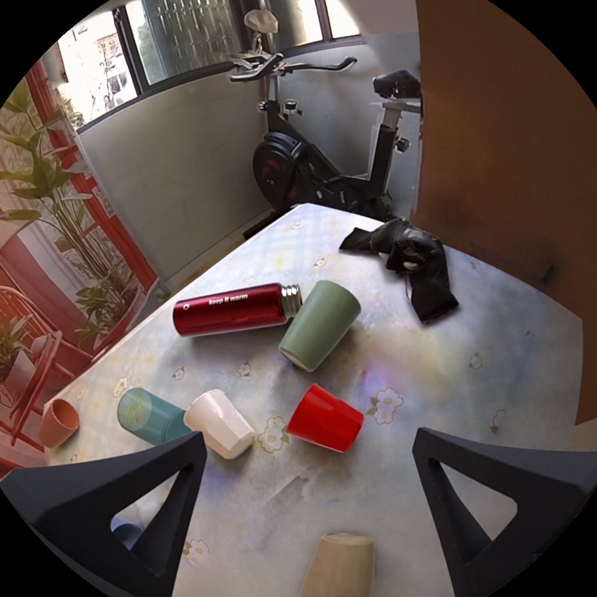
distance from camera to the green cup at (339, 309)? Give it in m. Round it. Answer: ~0.29 m
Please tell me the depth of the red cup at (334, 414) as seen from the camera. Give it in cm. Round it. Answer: ~22 cm
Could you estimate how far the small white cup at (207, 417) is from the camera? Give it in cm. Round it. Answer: ~23 cm
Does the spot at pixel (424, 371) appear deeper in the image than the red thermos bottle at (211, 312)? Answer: Nope
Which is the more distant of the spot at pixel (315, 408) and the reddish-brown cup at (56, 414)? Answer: The reddish-brown cup at (56, 414)
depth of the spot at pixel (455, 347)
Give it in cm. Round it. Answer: ~28 cm
